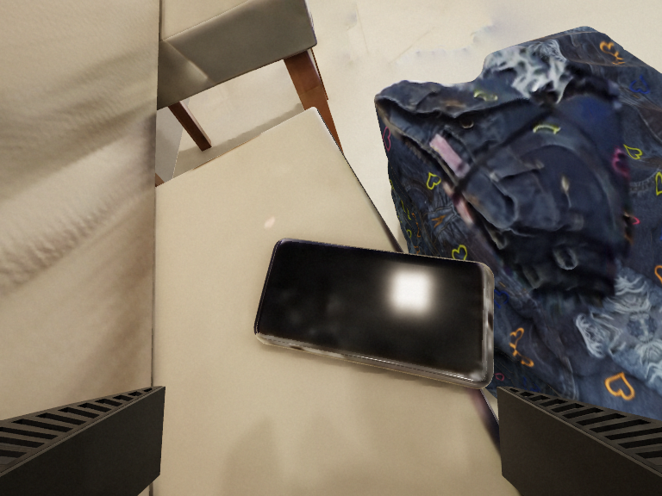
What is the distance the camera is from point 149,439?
11.0cm

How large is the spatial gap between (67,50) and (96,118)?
95 mm

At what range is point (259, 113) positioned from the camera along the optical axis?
1.31 meters

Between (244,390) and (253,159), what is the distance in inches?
8.62

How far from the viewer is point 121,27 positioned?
502 mm

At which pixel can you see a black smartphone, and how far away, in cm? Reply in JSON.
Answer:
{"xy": [325, 294], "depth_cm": 25.2}

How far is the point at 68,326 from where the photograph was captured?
23.4 cm

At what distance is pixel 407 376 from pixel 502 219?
285mm

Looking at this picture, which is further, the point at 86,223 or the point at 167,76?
the point at 167,76

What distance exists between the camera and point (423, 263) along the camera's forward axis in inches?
9.78

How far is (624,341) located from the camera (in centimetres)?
39.0

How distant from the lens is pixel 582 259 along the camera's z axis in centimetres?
42.3

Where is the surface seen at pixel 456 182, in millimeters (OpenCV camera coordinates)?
(172, -89, 503)

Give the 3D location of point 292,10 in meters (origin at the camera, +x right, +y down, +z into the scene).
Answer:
(-0.063, -0.392, 0.607)

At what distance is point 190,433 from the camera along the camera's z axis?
0.763 feet

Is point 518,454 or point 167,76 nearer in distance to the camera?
point 518,454

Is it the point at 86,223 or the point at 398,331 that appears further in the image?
the point at 86,223

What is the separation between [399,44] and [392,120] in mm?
911
